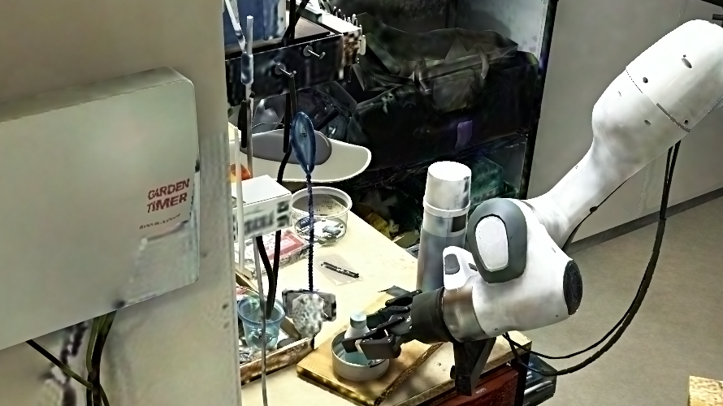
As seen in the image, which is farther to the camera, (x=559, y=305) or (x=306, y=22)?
(x=559, y=305)

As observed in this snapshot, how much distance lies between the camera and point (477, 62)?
2.715 metres

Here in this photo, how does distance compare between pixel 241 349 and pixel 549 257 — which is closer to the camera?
pixel 549 257

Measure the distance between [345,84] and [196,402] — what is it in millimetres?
2373

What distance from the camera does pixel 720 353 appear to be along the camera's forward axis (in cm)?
300.8

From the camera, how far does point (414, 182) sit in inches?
116.67

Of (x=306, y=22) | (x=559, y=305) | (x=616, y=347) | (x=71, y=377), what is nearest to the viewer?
(x=71, y=377)

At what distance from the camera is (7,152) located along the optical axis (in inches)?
23.97

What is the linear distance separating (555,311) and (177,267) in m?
0.650

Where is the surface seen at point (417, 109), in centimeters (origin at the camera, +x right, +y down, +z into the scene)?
(15.5, -25.6, 268.1)

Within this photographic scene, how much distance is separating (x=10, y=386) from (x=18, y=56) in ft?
0.819

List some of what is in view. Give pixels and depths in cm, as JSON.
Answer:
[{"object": "small plastic bag", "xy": [348, 272], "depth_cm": 168.8}]

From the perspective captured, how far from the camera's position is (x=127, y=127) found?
651 mm

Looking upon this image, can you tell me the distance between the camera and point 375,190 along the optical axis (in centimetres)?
306.9

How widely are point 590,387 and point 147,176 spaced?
2.396 m

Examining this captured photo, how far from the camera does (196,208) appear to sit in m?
0.710

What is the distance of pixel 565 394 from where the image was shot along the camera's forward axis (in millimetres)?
2826

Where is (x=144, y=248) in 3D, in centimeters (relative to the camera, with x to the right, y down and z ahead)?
(-15.5, 3.2, 69.7)
